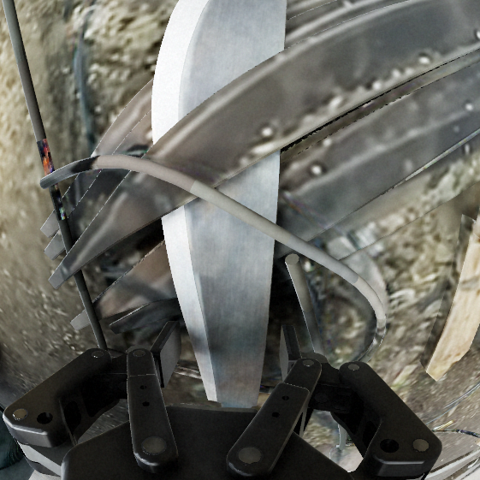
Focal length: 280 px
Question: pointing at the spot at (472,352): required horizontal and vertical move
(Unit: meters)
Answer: Right 0.209 metres, down 0.048 metres.

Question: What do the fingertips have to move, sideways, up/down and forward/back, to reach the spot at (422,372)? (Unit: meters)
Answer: Right 0.156 metres, down 0.060 metres, forward 0.024 metres.

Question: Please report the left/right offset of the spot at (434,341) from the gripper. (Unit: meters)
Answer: Right 0.145 metres.

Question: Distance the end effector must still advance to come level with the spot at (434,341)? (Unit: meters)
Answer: 0.005 metres.

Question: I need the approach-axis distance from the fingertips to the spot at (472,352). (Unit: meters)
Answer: 0.020 metres.

